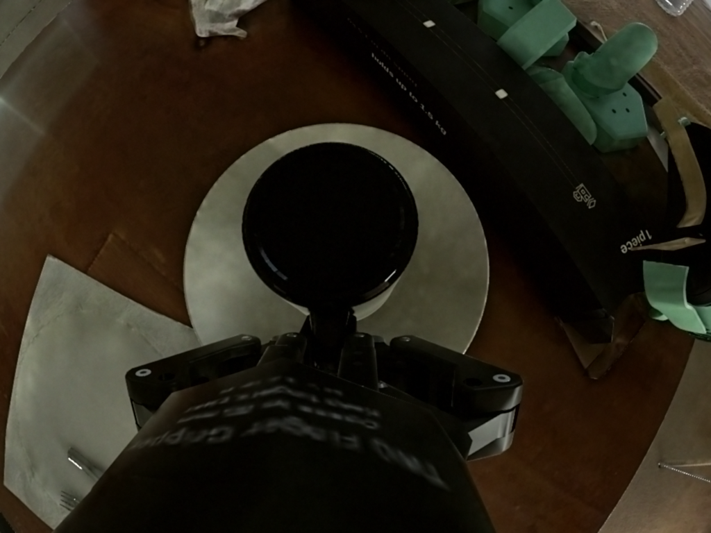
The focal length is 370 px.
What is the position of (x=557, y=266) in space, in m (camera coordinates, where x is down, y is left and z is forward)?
(0.000, -0.144, 0.233)

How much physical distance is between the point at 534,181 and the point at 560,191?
0.068ft

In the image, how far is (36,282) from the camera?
0.275 m

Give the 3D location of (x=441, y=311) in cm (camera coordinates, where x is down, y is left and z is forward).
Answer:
(3.2, -6.1, 25.5)

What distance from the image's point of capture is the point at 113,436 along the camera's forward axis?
246 millimetres

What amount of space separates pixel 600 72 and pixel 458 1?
17.6cm

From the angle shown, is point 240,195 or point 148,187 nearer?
point 240,195

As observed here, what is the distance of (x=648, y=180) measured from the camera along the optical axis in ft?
0.979

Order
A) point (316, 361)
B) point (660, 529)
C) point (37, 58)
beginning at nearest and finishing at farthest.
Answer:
1. point (316, 361)
2. point (37, 58)
3. point (660, 529)

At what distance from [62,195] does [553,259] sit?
1.500ft

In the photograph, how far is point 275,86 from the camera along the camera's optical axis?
1.032 ft

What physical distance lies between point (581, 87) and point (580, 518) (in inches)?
15.92

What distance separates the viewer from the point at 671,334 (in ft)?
0.869

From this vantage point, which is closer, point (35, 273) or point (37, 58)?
point (35, 273)

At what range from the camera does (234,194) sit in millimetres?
267

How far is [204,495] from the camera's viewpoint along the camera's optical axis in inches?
1.12

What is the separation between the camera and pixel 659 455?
92.6cm
